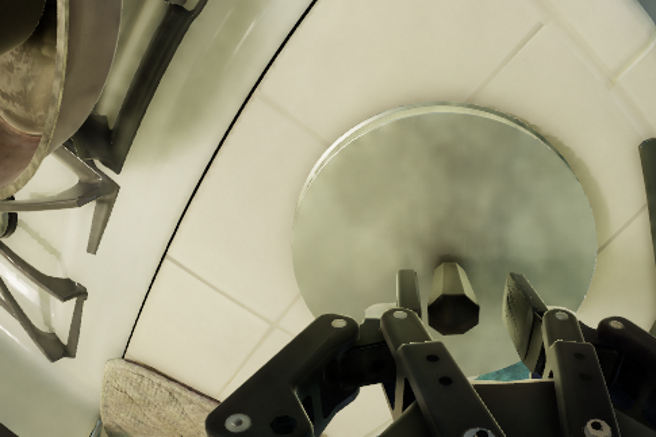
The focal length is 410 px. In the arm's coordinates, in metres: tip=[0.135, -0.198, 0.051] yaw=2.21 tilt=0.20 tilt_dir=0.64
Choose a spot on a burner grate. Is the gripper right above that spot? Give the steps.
Burner grate: at (141, 92)
Spot straight below the gripper: (452, 265)
Gap right in the picture ≈ -0.157 m
Gap up in the picture ≈ 0.079 m
Picture right, in the arm's axes = (cos(yaw), sin(yaw)) = (cos(2.21), sin(2.21)) = (-0.597, 0.803)
Picture up, in the arm's axes = (-sin(yaw), cos(yaw)) = (-0.803, -0.597)
Move = gap right × picture right + gap up × picture up = -0.157 × (-0.597, 0.803) + 0.079 × (-0.803, -0.597) = (0.030, -0.173) m
Goal = tip + move = (0.135, -0.198) + (0.030, -0.173) = (0.165, -0.371) m
Distance to move = √(0.030² + (-0.173)²) = 0.176 m
Lined up (within 0.02 m)? 0.176 ≥ 0.02, so no
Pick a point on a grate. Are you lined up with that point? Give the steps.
Grate: at (62, 292)
Spot straight below the gripper: (452, 265)
Gap right in the picture ≈ -0.267 m
Gap up in the picture ≈ -0.052 m
Picture right, in the arm's axes = (cos(yaw), sin(yaw)) = (cos(2.21), sin(2.21)) = (-0.597, 0.803)
Picture up, in the arm's axes = (-sin(yaw), cos(yaw)) = (-0.803, -0.597)
Move = gap right × picture right + gap up × picture up = -0.267 × (-0.597, 0.803) + (-0.052) × (-0.803, -0.597) = (0.201, -0.183) m
Goal = tip + move = (0.135, -0.198) + (0.201, -0.183) = (0.336, -0.381) m
Distance to move = √(0.201² + (-0.183)²) = 0.272 m
Lined up (within 0.02 m)? 0.272 ≥ 0.02, so no
